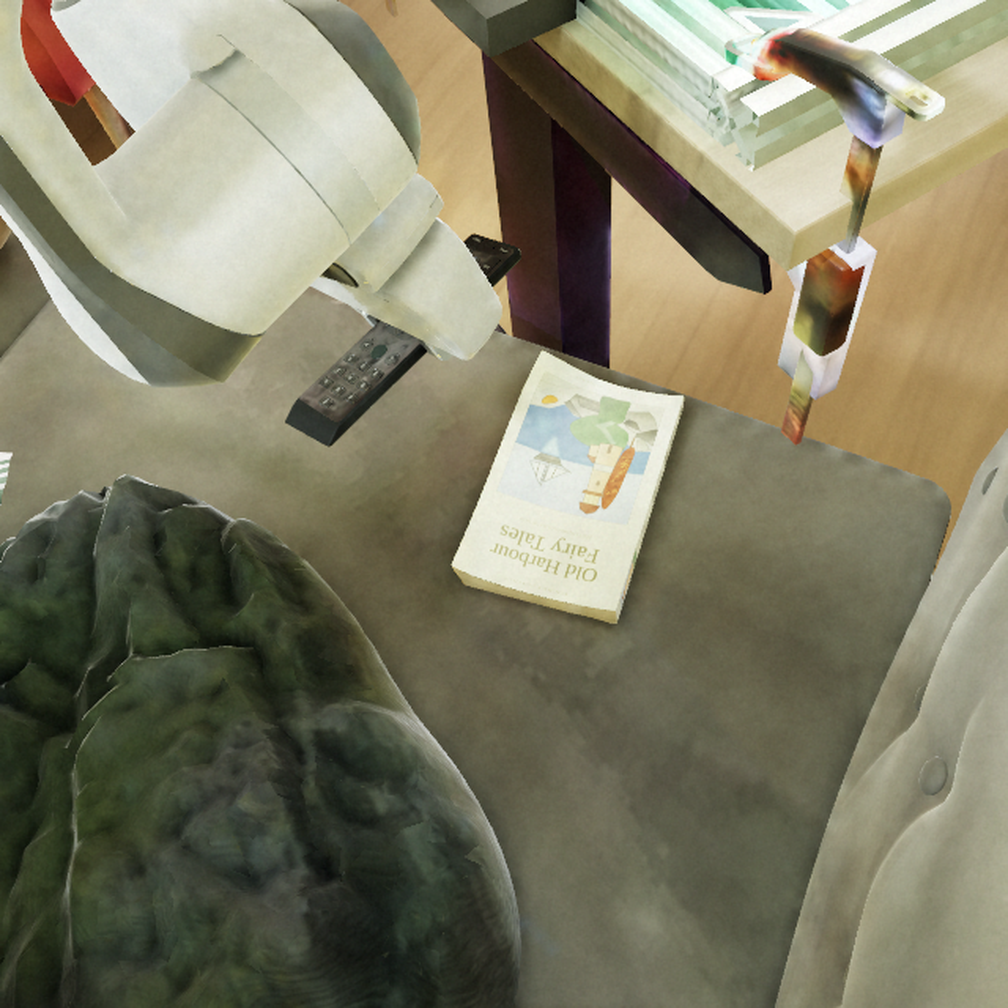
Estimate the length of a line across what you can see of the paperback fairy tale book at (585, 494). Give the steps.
Physical size ~ 12.6 cm
Edges: (493, 464), (650, 515)
Size in pixels = sqrt((650 - 493)**2 + (515 - 464)**2) = 165 px
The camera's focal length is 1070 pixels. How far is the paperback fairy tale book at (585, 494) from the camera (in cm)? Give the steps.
Depth = focal length * physical size / size in pixels = 1070 * 12.6 / 165 = 81.7 cm
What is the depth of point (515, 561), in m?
0.784
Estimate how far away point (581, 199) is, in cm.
83.3
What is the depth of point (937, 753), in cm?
49.2
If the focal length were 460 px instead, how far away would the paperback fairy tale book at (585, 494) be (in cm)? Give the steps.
Depth = focal length * physical size / size in pixels = 460 * 12.6 / 165 = 35.1 cm
